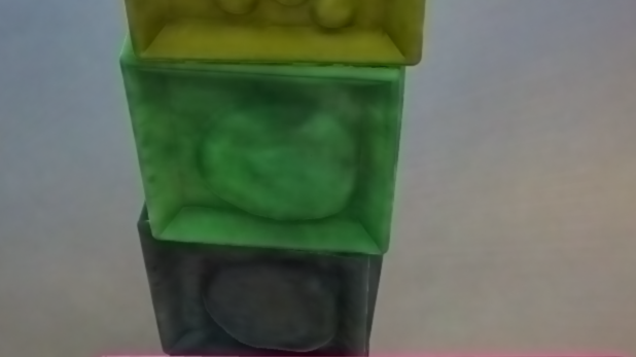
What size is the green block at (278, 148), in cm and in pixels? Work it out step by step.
True size ≈ 5.5 cm
Edge pixels: (133, 134), (398, 160)
Size in the image = √((398 − 133)² + (160 − 134)²) = 266 px
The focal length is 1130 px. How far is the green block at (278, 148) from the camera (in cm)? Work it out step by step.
Distance from the camera = focal length × true size / size in the image = 1130 × 5.5 / 266 = 23.4 cm
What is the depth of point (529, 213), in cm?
48.3
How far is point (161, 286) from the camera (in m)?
0.280
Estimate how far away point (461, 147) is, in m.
0.507
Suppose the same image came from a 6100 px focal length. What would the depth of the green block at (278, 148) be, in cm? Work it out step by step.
Distance from the camera = focal length × true size / size in the image = 6100 × 5.5 / 266 = 126.1 cm
